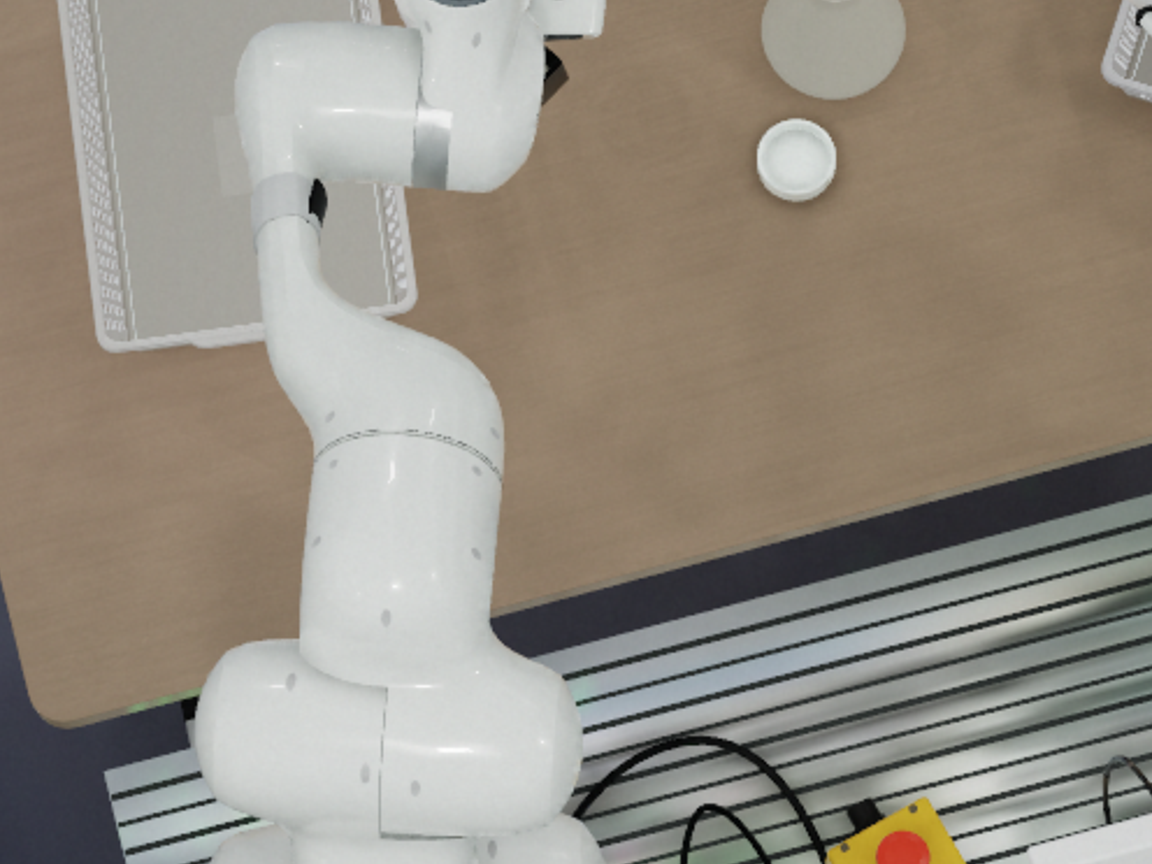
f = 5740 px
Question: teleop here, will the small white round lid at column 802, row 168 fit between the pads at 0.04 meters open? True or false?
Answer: false

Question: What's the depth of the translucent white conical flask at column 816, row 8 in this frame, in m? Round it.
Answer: approx. 3.9 meters

